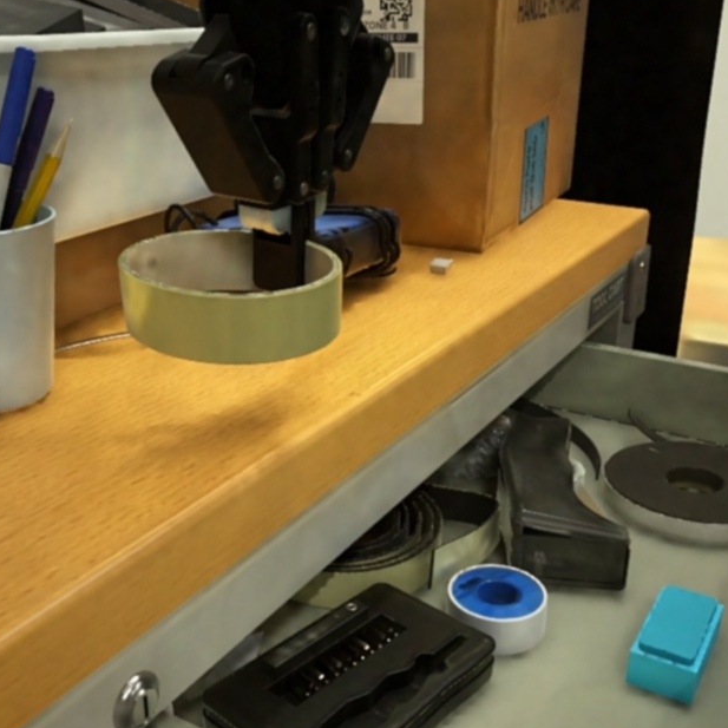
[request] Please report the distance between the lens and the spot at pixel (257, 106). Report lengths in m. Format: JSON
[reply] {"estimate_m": 0.354}
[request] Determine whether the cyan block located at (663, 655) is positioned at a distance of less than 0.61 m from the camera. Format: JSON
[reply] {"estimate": true}
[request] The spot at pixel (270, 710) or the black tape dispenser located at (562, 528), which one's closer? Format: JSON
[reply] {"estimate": "spot at pixel (270, 710)"}
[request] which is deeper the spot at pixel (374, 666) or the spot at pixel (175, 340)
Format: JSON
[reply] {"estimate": "spot at pixel (374, 666)"}
